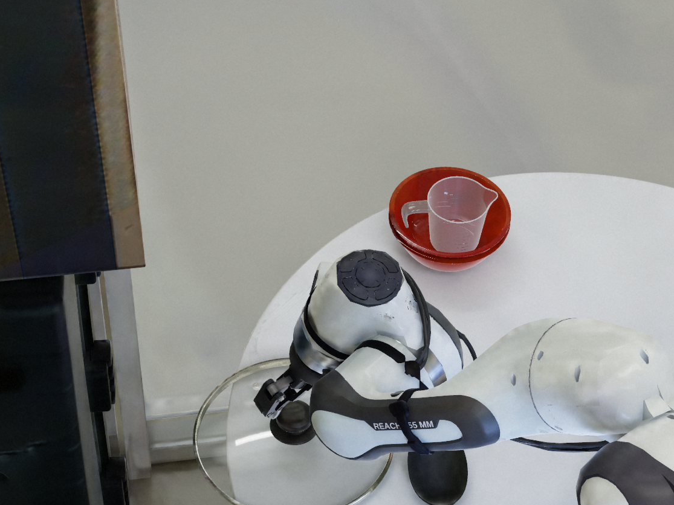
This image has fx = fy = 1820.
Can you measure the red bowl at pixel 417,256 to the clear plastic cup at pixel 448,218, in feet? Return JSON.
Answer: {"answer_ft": 0.3}
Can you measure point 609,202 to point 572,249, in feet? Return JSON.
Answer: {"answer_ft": 0.4}
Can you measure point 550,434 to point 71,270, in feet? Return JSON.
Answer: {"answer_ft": 2.1}
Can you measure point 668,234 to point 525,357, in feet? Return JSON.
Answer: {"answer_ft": 2.8}
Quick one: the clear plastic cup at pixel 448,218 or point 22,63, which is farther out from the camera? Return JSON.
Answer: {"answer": "clear plastic cup at pixel 448,218"}
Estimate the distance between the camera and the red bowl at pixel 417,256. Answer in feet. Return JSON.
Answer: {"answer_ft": 7.9}
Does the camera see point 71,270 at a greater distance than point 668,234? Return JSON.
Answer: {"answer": false}
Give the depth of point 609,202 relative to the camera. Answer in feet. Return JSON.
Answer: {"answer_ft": 8.3}
